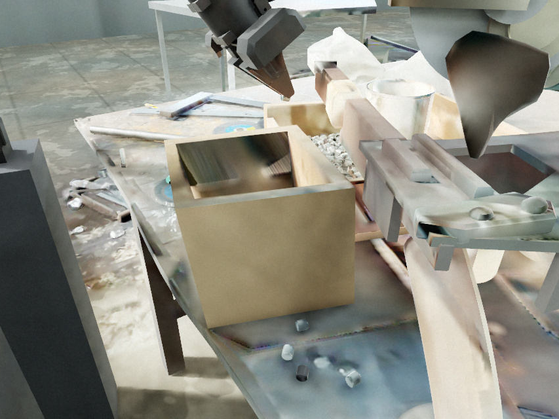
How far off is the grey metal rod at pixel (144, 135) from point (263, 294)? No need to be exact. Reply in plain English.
49 cm
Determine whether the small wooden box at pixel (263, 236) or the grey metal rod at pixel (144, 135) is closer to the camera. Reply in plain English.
It looks like the small wooden box is nearer.
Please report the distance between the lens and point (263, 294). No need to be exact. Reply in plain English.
38 cm.
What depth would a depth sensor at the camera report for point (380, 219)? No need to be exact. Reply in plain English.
29 cm, roughly.
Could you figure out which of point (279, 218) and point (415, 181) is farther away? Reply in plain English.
Point (279, 218) lies farther out.
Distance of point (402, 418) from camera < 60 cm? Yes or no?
yes
